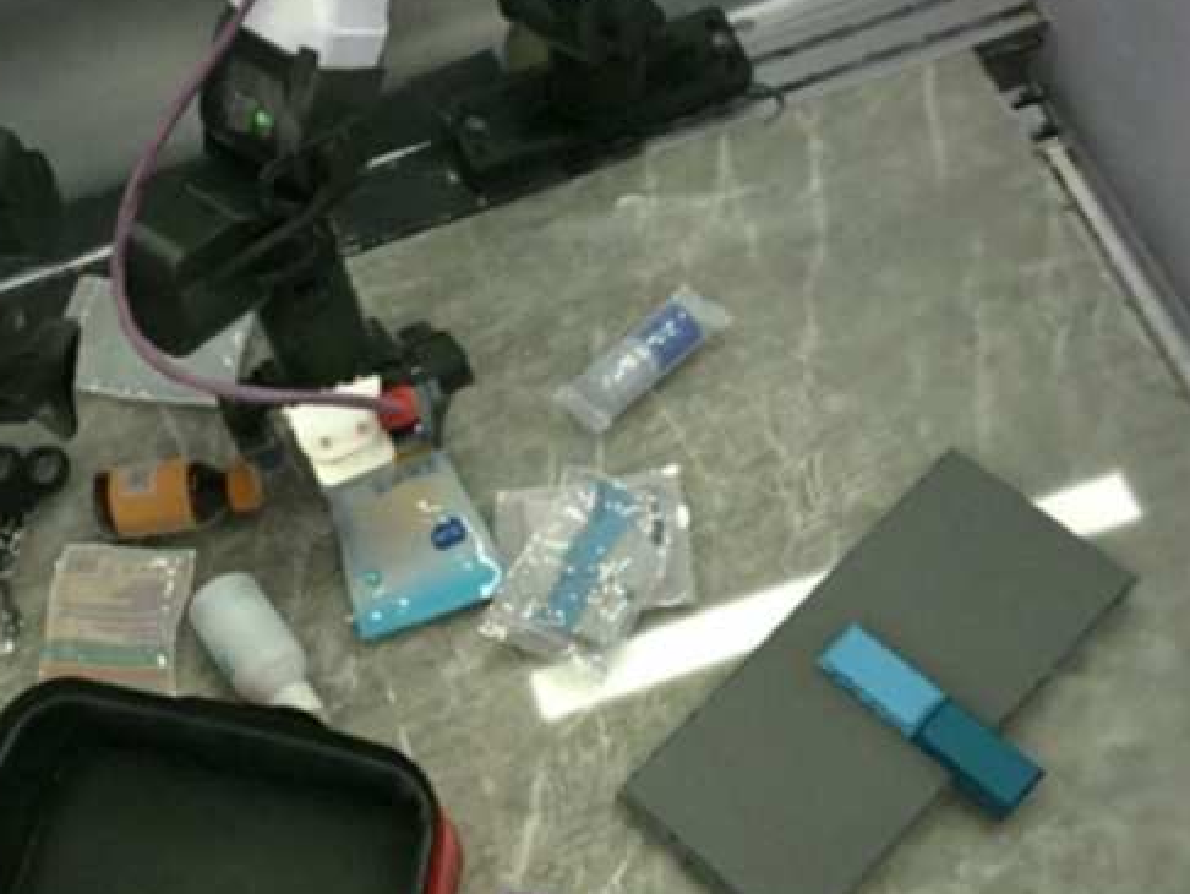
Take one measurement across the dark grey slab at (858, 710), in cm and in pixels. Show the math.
Real size ~ 28.8 cm
Edge pixels: (704, 876), (1043, 512)
Apparent size = sqrt((1043 - 704)**2 + (876 - 512)**2) = 497 px
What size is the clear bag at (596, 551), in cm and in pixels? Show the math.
Real size ~ 11.7 cm
Edge pixels: (541, 653), (633, 485)
Apparent size = sqrt((633 - 541)**2 + (653 - 485)**2) = 192 px
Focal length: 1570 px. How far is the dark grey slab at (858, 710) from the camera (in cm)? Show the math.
Distance = focal length * real size / apparent size = 1570 * 28.8 / 497 = 91.0 cm
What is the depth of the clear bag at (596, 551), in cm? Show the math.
Distance = focal length * real size / apparent size = 1570 * 11.7 / 192 = 95.7 cm
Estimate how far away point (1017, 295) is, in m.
0.981
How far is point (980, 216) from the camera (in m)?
1.007
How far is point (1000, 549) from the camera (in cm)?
88.9
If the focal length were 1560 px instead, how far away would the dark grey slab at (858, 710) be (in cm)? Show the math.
Distance = focal length * real size / apparent size = 1560 * 28.8 / 497 = 90.4 cm
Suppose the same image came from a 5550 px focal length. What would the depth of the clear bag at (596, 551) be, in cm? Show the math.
Distance = focal length * real size / apparent size = 5550 * 11.7 / 192 = 338.2 cm
